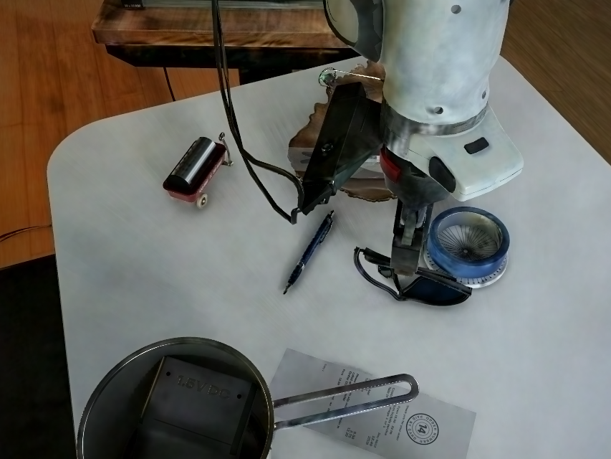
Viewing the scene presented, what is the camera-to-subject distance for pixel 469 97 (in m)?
0.489

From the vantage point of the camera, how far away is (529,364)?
0.685m

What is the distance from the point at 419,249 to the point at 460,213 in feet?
0.739

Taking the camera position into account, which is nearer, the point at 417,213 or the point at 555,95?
the point at 417,213

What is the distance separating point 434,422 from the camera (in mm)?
646

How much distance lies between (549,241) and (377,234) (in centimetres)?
21.8

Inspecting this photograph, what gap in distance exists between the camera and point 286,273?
0.773 metres

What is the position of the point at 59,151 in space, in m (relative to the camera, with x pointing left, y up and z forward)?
(0.370, 0.117, 0.929)

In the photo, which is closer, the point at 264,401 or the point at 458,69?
the point at 458,69

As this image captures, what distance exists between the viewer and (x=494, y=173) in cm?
49.9

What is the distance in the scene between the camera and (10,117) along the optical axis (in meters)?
2.096

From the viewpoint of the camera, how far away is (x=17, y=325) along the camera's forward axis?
985 mm

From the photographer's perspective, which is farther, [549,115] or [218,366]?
[549,115]

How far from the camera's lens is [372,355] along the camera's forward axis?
698 millimetres

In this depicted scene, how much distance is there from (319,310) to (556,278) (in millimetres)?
290

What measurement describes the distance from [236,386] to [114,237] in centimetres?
33.0

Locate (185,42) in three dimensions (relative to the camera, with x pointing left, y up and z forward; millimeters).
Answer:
(217, 336, 1119)
